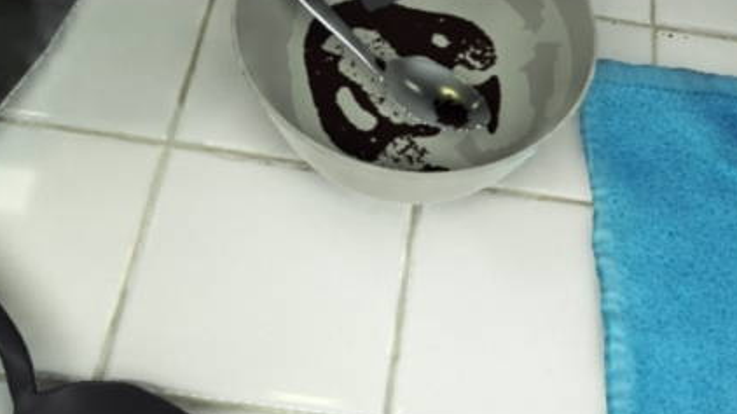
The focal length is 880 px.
What distance separates the metal spoon seen at (456, 110) from the camera? Answer in meters.
Around 0.393 m.
i need the depth for pixel (704, 14)
Answer in meters.
Around 0.445 m.
What's the straight distance from the metal spoon seen at (456, 110) over to pixel (704, 14)? Answer in meters.
Around 0.157 m.
Checking: how far is pixel (446, 268) from my camera right now? Answer in meters.
Around 0.373 m.
